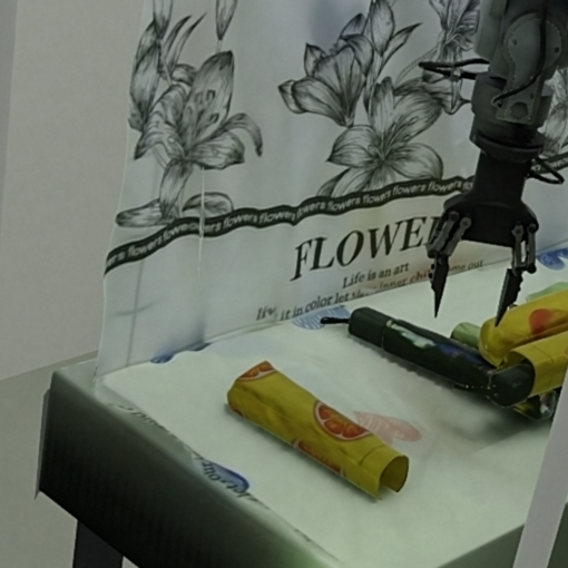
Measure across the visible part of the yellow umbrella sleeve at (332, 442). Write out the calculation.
Physical span ≈ 20.4 cm
Edges: (238, 377), (400, 489)
Span in pixels = √((400 - 238)² + (489 - 377)²) = 197 px
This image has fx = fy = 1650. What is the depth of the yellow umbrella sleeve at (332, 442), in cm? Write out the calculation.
Depth = focal length · physical span / span in pixels = 1650 · 20.4 / 197 = 170.9 cm
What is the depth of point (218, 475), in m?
1.573
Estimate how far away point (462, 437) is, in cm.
170.4
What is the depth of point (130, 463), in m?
1.643
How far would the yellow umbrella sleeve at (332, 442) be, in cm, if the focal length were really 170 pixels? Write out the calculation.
Depth = focal length · physical span / span in pixels = 170 · 20.4 / 197 = 17.6 cm
